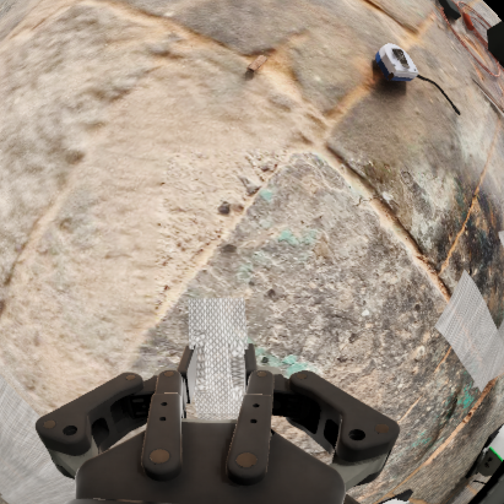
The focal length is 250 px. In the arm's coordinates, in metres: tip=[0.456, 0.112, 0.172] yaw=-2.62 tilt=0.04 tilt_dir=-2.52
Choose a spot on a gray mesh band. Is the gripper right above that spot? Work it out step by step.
Gray mesh band: pixel (475, 320)
Spot straight below the gripper: (221, 315)
Gap right in the image ≈ 0.399 m
Gap up in the image ≈ -0.048 m
Image right, in the arm's axes = (cos(yaw), sin(yaw)) = (cos(-2.62), sin(-2.62)) = (-0.867, -0.498)
Image up, in the arm's axes = (-sin(yaw), cos(yaw)) = (0.498, -0.867)
Move = gap right * image right + gap up * image up = 0.399 * (-0.867, -0.498) + (-0.048) * (0.498, -0.867) = (-0.370, -0.157) m
Goal = tip + move = (0.456, 0.112) + (-0.370, -0.157) = (0.086, -0.045) m
Distance to move = sqrt((-0.370)^2 + (-0.157)^2) = 0.402 m
Lined up (within 0.02 m)? 0.402 >= 0.02, so no
